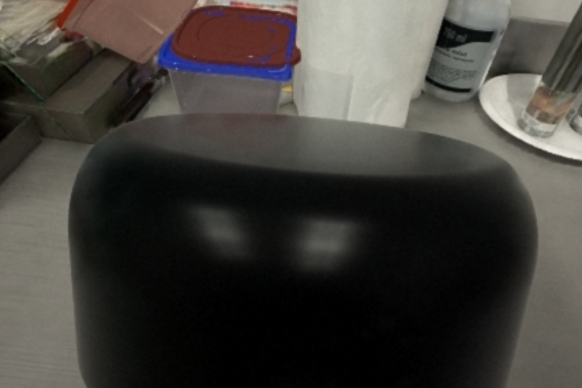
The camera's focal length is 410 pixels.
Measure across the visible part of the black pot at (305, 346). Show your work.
Physical size ≈ 17.5 cm
Edge pixels: (73, 315), (524, 315)
Size in pixels = 524 − 73 = 451 px
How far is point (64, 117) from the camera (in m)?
0.466
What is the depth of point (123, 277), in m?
0.136
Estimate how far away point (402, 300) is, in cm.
12.6
